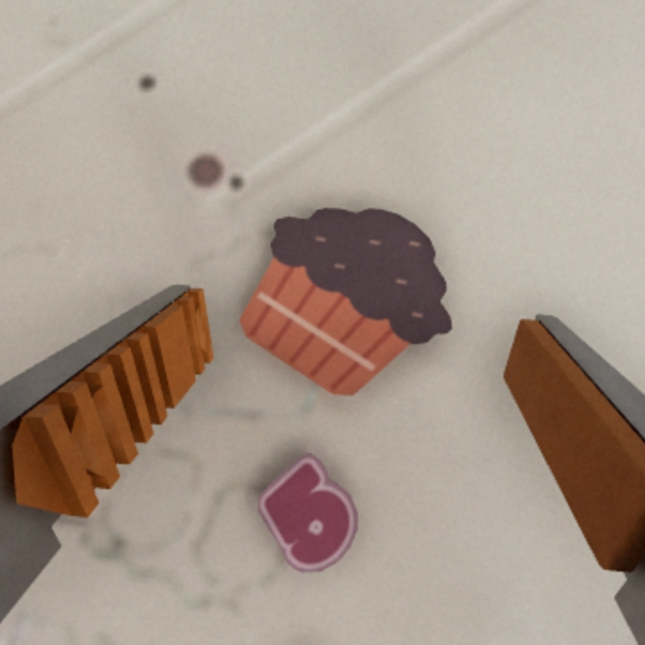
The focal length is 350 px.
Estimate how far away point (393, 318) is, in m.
0.089
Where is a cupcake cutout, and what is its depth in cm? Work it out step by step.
Position in the image: (386, 285)
Opposite edges: (267, 268), (446, 333)
Apparent span = sqrt((446 - 267)^2 + (333 - 268)^2) = 190 px
Physical span ≈ 4.9 cm
Depth = focal length * physical span / apparent span = 350 * 4.9 / 190 = 9.0 cm
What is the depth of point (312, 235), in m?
0.091
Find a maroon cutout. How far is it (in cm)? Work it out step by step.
Position in the image: (307, 497)
Opposite edges: (276, 480), (343, 556)
Apparent span = sqrt((343 - 276)^2 + (556 - 480)^2) = 101 px
Physical span ≈ 2.4 cm
Depth = focal length * physical span / apparent span = 350 * 2.4 / 101 = 8.3 cm
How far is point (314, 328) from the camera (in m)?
0.089
